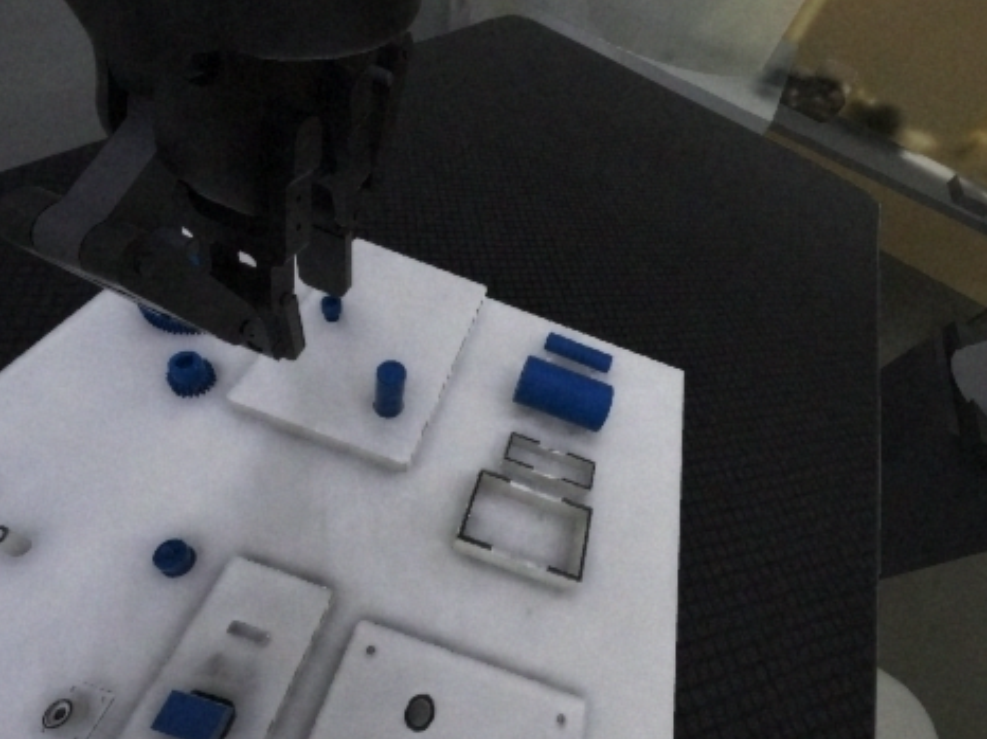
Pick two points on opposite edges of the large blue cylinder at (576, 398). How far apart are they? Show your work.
Actual span ~ 6.0 cm
Endpoints: (519, 377), (609, 411)
Span in the image = sqrt((609 - 519)**2 + (411 - 377)**2) = 96 px
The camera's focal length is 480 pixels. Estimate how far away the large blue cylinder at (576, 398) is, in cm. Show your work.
Distance = focal length * actual span / span in the image = 480 * 6.0 / 96 = 30.0 cm
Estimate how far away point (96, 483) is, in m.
0.23
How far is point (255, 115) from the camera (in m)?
0.11
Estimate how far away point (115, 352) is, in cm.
27.3
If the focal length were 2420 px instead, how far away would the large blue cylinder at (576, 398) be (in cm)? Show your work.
Distance = focal length * actual span / span in the image = 2420 * 6.0 / 96 = 151.2 cm
